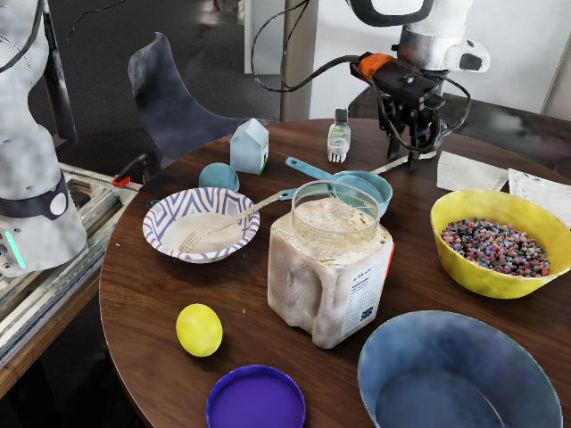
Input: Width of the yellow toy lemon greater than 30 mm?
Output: Yes
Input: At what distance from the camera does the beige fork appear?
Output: 647 mm
